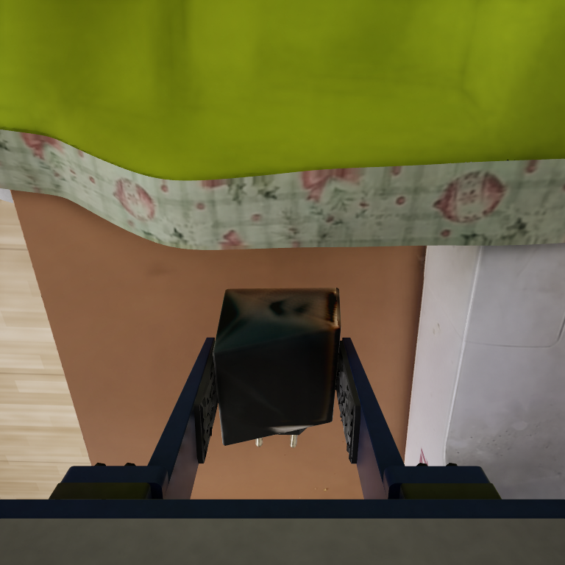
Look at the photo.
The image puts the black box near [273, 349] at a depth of 18.0 cm.
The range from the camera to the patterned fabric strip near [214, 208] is 21.0 cm.
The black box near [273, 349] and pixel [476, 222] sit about 10.5 cm from each other.
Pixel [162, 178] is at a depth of 21.1 cm.
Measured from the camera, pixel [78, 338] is 34.0 cm away.
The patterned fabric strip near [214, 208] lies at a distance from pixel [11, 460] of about 187.2 cm.
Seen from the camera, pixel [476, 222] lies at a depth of 20.0 cm.
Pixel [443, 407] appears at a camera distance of 28.7 cm.
